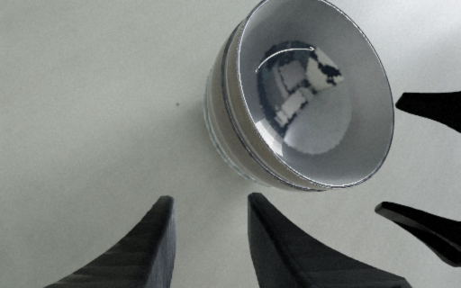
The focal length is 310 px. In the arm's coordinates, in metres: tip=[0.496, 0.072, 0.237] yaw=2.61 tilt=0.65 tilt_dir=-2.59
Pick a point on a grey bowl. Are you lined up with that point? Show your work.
Grey bowl: pixel (336, 94)
Spot straight below the gripper: (147, 212)
Error right in the picture: about 0.149 m
Error up in the picture: about 0.098 m
Picture right, in the arm's axes = (cos(yaw), sin(yaw)) = (cos(2.61), sin(2.61)) = (-0.862, 0.507)
Picture up, in the arm's axes = (-sin(yaw), cos(yaw)) = (-0.507, -0.862)
Move = error right * picture right + error up * picture up = 0.149 * (-0.862, 0.507) + 0.098 * (-0.507, -0.862) = (-0.178, -0.009) m
Target = tip + move = (0.496, 0.072) + (-0.178, -0.009) = (0.318, 0.063) m
Length of the move = sqrt((-0.178)^2 + (-0.009)^2) = 0.178 m
Lined up (within 0.02 m)? 0.178 >= 0.02, so no
